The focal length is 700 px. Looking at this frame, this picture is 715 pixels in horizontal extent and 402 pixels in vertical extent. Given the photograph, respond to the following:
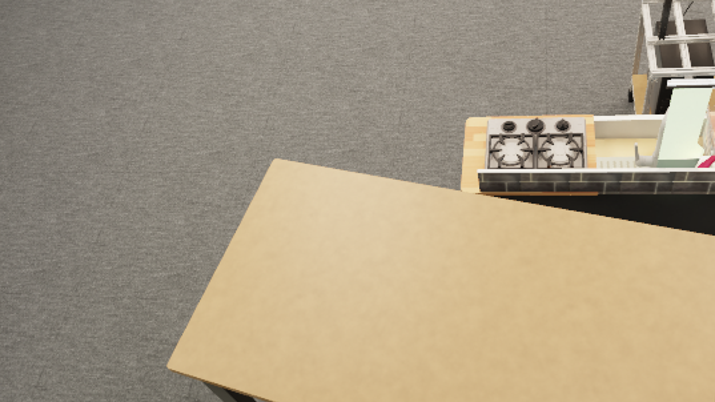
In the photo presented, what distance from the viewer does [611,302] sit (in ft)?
5.078

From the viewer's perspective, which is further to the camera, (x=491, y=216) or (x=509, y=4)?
(x=509, y=4)

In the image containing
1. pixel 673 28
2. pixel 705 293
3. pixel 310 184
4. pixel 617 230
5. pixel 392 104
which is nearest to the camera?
pixel 705 293

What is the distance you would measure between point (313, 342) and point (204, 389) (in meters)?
0.944

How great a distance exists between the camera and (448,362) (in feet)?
5.087

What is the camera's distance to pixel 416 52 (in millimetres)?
3149

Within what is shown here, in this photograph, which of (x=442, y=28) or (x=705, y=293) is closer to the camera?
(x=705, y=293)

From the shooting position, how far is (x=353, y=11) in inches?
133.92

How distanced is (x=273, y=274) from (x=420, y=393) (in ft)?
1.595

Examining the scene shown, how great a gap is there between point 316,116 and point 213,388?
150.8cm

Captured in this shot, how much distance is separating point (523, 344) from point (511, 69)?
1703 millimetres

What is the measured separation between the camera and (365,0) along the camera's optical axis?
11.249 feet

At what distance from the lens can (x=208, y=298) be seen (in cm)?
177.7

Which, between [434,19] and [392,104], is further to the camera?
[434,19]

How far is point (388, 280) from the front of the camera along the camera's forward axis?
1699 millimetres

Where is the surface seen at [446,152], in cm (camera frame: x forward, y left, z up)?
(279.1, -35.7, 19.5)

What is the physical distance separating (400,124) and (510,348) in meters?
1.537

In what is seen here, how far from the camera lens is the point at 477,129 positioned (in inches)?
84.66

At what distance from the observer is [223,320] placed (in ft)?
5.686

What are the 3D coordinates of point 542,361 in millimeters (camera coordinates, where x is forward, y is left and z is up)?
(1507, -398, -345)

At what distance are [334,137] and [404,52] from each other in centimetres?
55.0

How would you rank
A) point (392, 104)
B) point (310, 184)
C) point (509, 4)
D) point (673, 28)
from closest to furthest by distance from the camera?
1. point (310, 184)
2. point (673, 28)
3. point (392, 104)
4. point (509, 4)

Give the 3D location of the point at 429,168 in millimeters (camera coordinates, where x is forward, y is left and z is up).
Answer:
(2764, -284, 129)
